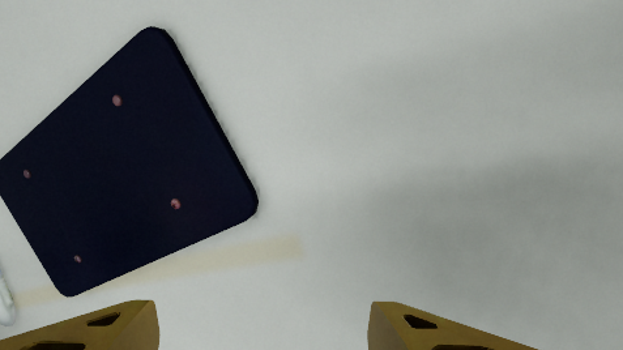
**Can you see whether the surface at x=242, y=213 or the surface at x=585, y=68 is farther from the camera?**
The surface at x=242, y=213.

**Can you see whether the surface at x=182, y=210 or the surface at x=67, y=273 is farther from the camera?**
The surface at x=67, y=273.

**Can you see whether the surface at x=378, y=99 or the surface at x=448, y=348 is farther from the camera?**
The surface at x=378, y=99.

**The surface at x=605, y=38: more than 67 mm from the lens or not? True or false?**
true

